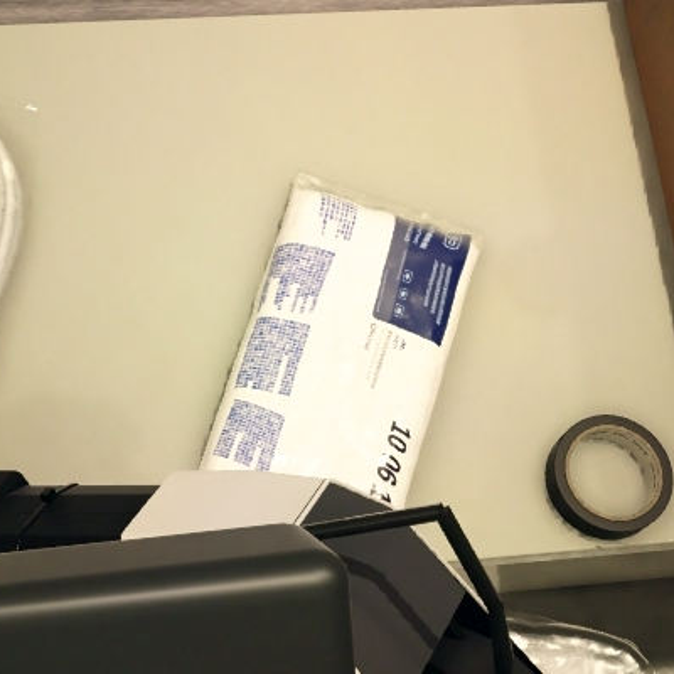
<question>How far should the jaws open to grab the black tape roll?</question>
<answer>Roughly 2.4 in</answer>
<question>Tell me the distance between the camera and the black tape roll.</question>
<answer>Roughly 34.6 in</answer>
